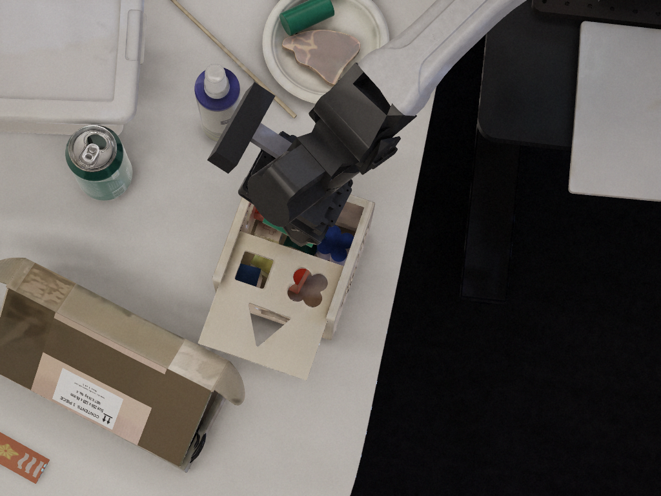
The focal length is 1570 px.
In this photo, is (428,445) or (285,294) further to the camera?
(428,445)

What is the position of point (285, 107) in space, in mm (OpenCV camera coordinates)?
(-54, -167, 1874)

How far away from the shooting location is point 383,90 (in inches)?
56.23

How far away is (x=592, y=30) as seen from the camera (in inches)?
68.71

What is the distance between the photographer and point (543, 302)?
2602mm

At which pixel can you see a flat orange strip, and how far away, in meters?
[32,464], 1.781 meters

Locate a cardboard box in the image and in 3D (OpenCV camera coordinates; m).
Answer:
(54, 358), at (-0.303, 0.121, 1.724)

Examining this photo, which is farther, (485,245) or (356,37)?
(485,245)

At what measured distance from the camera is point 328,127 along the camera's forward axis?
4.887ft

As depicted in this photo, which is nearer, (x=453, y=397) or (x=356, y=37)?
(x=356, y=37)

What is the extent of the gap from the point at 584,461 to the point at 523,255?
0.353 metres

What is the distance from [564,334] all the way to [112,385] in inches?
42.28

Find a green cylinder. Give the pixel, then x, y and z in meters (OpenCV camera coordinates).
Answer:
(323, 11), at (-0.008, -0.282, 1.876)

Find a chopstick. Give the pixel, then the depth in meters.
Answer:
[190,15], 1.895 meters

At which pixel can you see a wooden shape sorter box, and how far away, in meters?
[331,280], 1.705 meters

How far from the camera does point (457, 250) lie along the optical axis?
2.617 m

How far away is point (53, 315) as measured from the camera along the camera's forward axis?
1693mm

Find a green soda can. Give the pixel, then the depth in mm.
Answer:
(97, 151), 1739 mm

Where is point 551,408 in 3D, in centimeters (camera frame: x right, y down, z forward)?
(36.1, 26.2, 256.6)

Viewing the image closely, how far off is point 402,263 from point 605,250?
1.115ft

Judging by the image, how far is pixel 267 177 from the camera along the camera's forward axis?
1461 millimetres

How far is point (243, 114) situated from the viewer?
1.556m

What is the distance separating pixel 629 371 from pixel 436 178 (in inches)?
17.74
